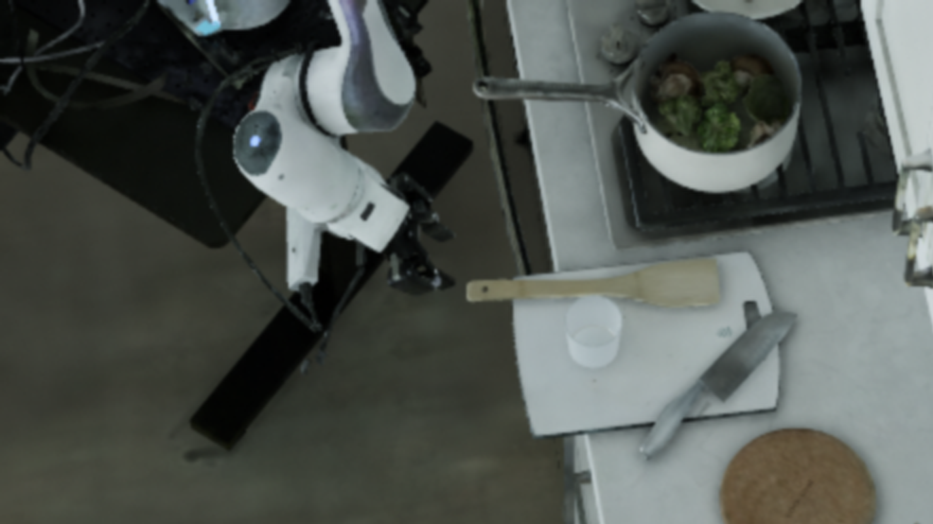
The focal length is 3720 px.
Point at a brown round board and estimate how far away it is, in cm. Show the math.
Position in the image: (800, 520)
Edges: (719, 500), (875, 500)
Span in pixels = 875 - 719 = 156 px
Actual span: about 18.2 cm
Distance from the camera = focal length * actual span / span in pixels = 3720 * 18.2 / 156 = 434.0 cm
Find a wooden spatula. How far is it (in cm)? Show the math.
Position in the image: (675, 274)
Edges: (469, 283), (718, 283)
Span in pixels = 718 - 469 = 249 px
Actual span: about 29.7 cm
Distance from the camera = focal length * actual span / span in pixels = 3720 * 29.7 / 249 = 443.7 cm
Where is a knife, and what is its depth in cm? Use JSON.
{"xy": [770, 329], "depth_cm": 442.3}
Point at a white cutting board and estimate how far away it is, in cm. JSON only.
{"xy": [635, 385], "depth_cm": 438.5}
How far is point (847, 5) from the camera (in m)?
4.662
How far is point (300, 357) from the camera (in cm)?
536.9
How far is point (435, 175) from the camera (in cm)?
549.8
